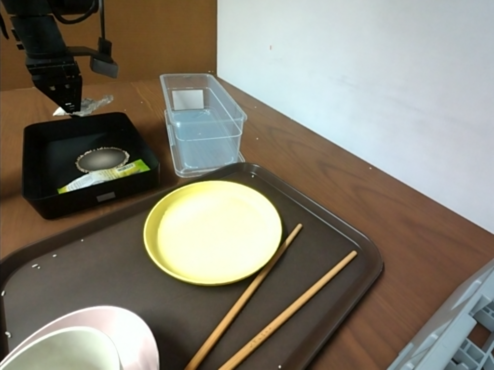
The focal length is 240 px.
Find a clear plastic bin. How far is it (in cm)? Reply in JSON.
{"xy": [196, 108], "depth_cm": 69.1}
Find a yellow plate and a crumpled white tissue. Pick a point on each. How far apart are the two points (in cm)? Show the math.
Yellow plate: pixel (216, 221), depth ~ 36.3 cm
Crumpled white tissue: pixel (87, 106), depth ~ 46.4 cm
Difference across the image ~ 33.2 cm
Depth difference = 46.4 - 36.3 = 10.1 cm
Straight-line distance = sqrt(difference across the image**2 + depth difference**2) = sqrt(33.2**2 + 10.1**2) = 34.7 cm
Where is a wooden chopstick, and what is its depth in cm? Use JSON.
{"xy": [233, 362], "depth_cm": 22.1}
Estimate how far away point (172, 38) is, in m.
0.876
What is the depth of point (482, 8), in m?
0.337
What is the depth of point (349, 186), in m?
0.471
